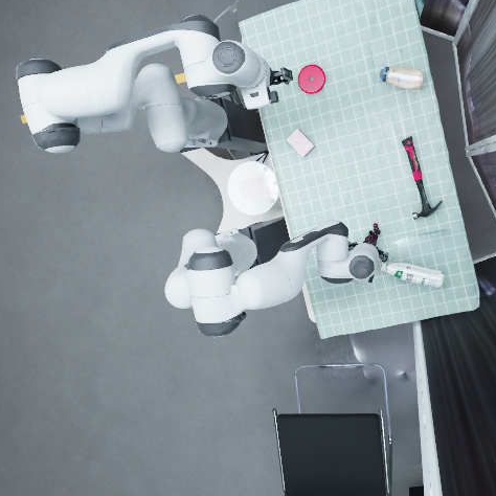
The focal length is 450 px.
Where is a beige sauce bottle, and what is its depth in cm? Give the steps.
Location: (416, 80)
Opposite edges: (379, 72), (423, 81)
Size in pixels = sqrt((423 - 379)^2 + (81 - 72)^2) = 45 px
Actual size ≈ 15.0 cm
Depth = focal length * actual size / size in pixels = 450 * 15.0 / 45 = 150.0 cm
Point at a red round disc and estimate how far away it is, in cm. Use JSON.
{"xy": [312, 72], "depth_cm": 157.1}
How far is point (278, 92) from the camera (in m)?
1.618
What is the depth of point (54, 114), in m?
1.008
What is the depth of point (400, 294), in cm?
165.0
